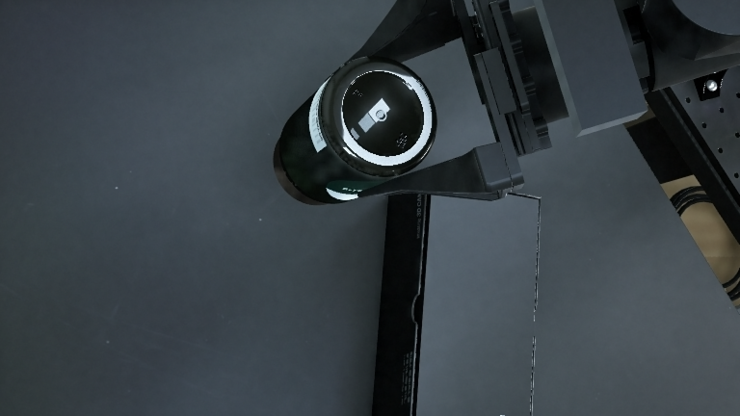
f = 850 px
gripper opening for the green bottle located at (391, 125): 0.062 meters
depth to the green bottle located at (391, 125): 0.434 meters
